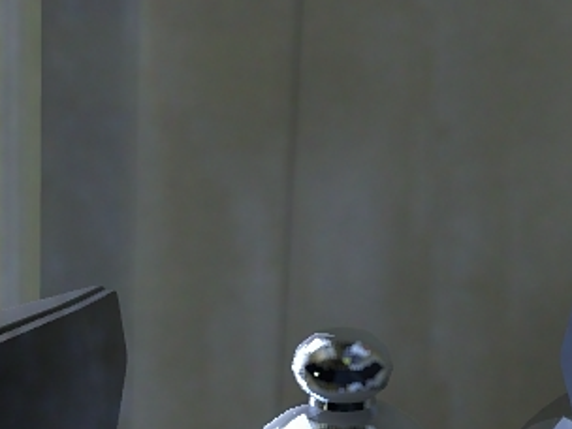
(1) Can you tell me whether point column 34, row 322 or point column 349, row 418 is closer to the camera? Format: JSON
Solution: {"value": "point column 34, row 322"}
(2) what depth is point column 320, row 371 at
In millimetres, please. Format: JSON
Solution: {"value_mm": 105}
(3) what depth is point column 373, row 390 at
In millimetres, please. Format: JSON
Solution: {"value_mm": 106}
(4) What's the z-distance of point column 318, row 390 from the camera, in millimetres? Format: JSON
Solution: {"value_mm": 106}
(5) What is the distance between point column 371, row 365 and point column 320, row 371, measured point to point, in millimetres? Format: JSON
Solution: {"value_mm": 5}
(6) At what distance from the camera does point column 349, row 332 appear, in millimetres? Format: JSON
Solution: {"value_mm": 109}
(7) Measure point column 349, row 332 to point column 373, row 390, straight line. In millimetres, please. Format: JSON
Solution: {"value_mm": 7}
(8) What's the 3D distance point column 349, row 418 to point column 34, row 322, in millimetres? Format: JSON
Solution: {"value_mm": 43}
